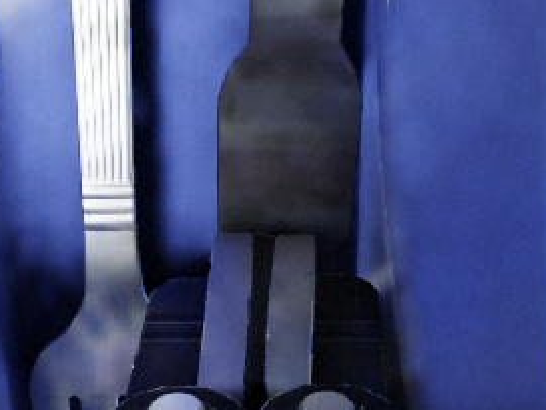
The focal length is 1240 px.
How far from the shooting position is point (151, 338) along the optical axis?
130 mm

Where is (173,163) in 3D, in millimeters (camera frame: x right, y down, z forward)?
(-12, -5, 148)

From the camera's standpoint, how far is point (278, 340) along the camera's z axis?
121 millimetres

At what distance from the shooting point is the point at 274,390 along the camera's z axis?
4.45 inches

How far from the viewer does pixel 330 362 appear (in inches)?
4.91

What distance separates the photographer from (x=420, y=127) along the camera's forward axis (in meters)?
0.135

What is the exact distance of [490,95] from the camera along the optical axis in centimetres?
13.5

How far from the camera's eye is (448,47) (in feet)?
0.443

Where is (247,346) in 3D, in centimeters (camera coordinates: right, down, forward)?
(-0.2, 1.4, 12.0)

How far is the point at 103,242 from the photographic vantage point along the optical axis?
14.1 cm
